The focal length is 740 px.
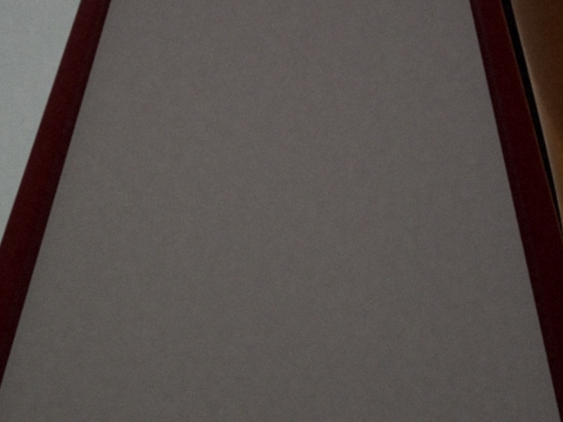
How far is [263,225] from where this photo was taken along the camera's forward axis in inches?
2.79

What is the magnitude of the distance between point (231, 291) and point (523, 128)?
0.111 ft

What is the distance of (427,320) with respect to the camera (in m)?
0.065

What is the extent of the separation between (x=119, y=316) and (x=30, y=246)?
1.0 centimetres

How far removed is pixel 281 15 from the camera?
0.297 ft

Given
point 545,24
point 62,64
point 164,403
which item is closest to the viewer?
point 164,403

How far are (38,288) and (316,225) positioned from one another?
0.026m

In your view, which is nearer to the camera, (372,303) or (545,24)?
(372,303)

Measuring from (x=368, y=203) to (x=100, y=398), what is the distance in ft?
0.101

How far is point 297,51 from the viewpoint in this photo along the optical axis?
0.284 feet

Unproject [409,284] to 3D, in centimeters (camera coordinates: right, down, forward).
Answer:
(1.1, 0.7, 6.7)

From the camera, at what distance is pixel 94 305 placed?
0.214 ft

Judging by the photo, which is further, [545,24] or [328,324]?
[545,24]

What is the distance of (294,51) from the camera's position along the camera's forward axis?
0.086m

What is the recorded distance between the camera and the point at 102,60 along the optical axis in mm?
85

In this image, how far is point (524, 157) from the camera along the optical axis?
7.3 centimetres

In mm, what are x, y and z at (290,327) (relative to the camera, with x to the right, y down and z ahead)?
(1, 10, 64)

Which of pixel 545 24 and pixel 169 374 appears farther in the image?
pixel 545 24

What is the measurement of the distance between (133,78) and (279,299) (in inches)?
1.31

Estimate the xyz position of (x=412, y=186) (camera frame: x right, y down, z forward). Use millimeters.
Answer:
(13, -3, 74)

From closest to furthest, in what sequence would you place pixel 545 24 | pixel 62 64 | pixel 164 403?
1. pixel 164 403
2. pixel 62 64
3. pixel 545 24

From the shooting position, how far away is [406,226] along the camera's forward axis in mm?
71
